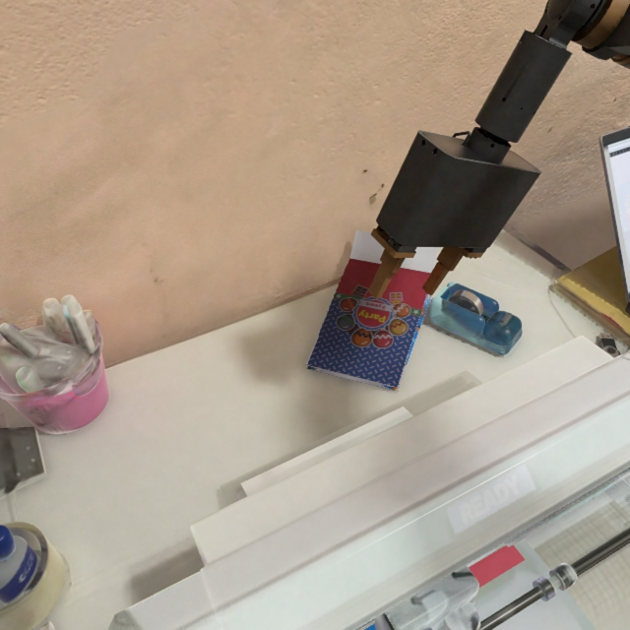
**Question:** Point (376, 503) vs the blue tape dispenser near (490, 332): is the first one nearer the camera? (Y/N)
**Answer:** Y

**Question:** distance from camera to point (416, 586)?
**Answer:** 41.8 centimeters

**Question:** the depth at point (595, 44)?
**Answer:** 45.3 centimeters

